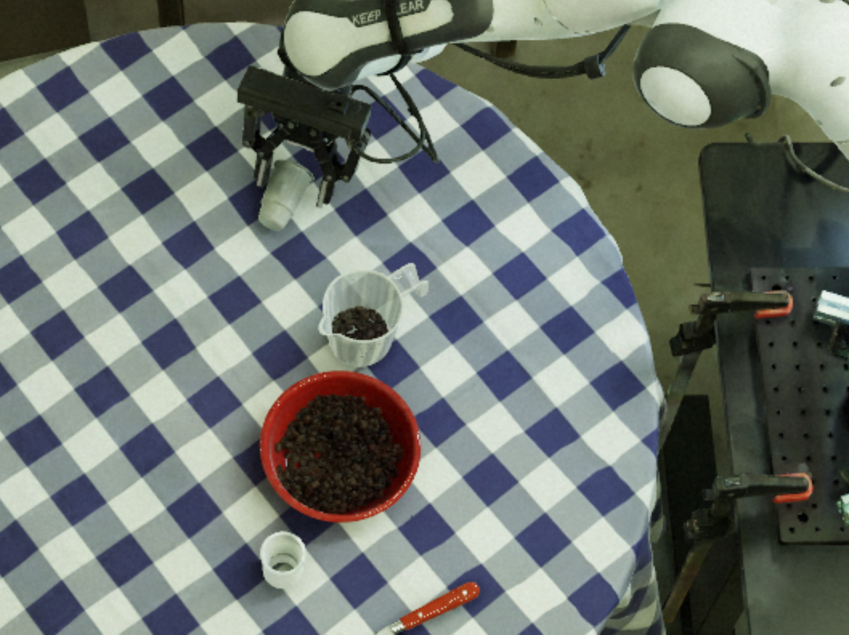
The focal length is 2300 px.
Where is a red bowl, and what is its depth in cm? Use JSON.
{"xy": [339, 382], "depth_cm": 236.9}
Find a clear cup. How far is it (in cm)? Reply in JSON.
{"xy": [389, 307], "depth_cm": 242.1}
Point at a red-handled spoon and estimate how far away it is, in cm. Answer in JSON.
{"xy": [454, 598], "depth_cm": 230.2}
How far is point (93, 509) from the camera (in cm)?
234.8
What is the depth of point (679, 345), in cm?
247.5
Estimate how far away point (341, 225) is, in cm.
250.6
